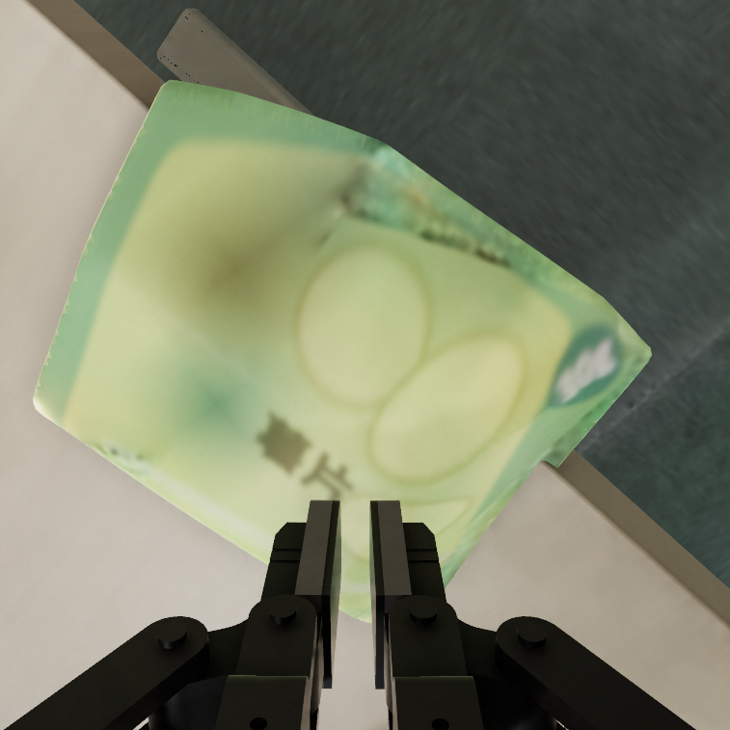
Prompt: Any idea how far the spot at pixel column 362, row 493 is from the spot at pixel column 467, row 365?
Options: 0.8 cm | 4.4 cm | 1.4 cm | 2.5 cm
Response: 4.4 cm

Prompt: How far is the spot at pixel column 467, row 365 from where the picture was taken?
Options: 22.1 cm | 11.4 cm
Response: 22.1 cm

Prompt: Checking: how far is the spot at pixel column 492, row 565 from my camera right now?
Options: 11.9 cm | 25.4 cm
Response: 25.4 cm

Prompt: What's the difference between how far the spot at pixel column 108, row 580 is and how far the spot at pixel column 262, row 362 is from the camera?
Options: 11.2 cm | 17.3 cm | 7.2 cm
Response: 7.2 cm

